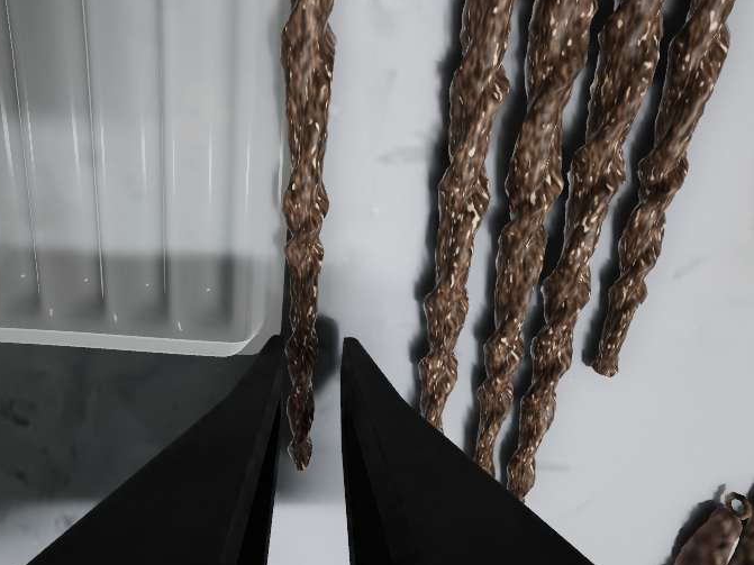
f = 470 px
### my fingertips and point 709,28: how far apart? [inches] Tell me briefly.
4.3 inches, roughly.

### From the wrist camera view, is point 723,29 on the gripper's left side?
No.

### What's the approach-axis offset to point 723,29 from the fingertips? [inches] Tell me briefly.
0.7 inches in the pointing direction.

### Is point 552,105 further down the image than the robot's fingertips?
No.

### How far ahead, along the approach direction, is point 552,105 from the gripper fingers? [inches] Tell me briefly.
Point 552,105 is 0.4 inches ahead.

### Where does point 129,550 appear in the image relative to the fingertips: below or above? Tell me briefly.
Point 129,550 appears below the fingertips in the image.

